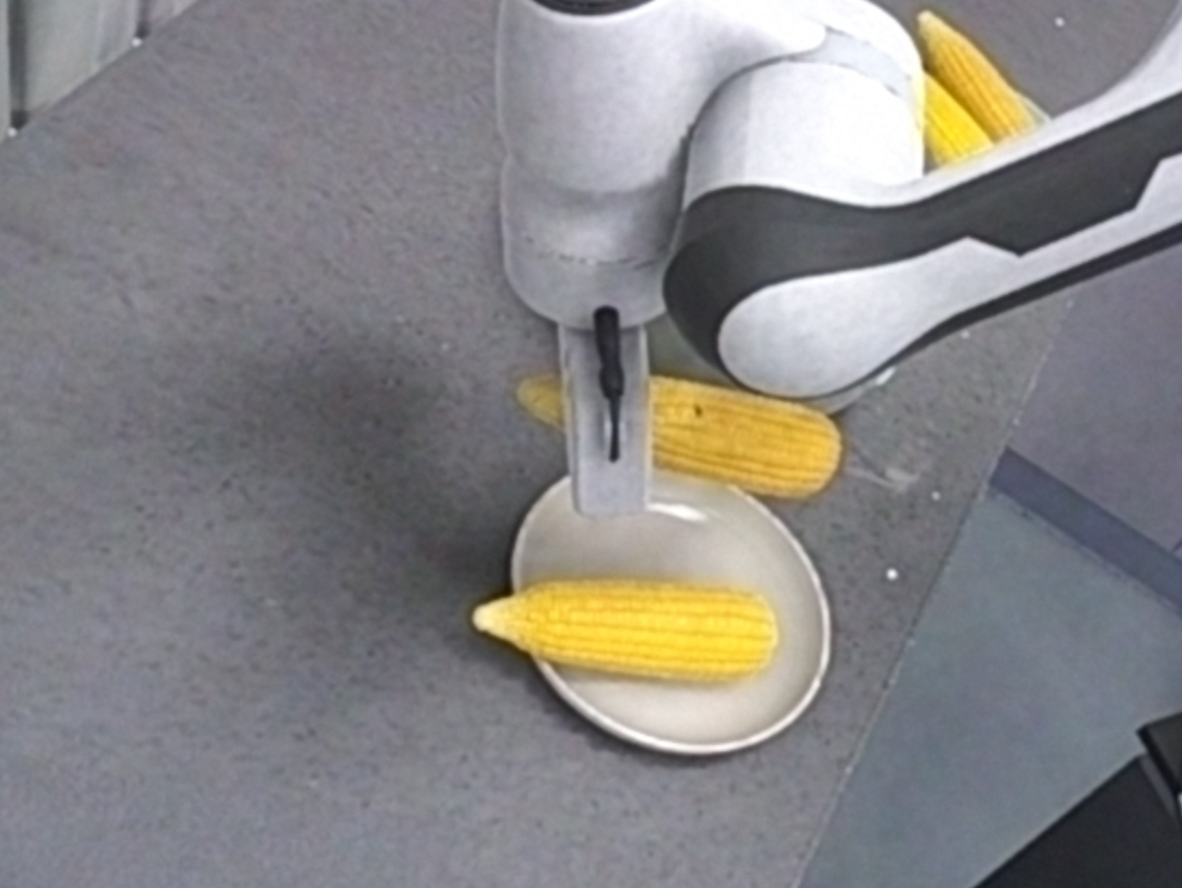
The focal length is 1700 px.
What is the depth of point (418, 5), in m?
1.255
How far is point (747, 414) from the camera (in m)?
0.913
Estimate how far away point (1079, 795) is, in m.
2.152
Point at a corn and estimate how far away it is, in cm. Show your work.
Location: (784, 432)
Endpoints: (729, 485), (748, 394)
Span in the image = sqrt((748 - 729)**2 + (485 - 394)**2) = 93 px
Actual span ~ 5.0 cm
Distance = focal length * actual span / span in the image = 1700 * 5.0 / 93 = 91.4 cm
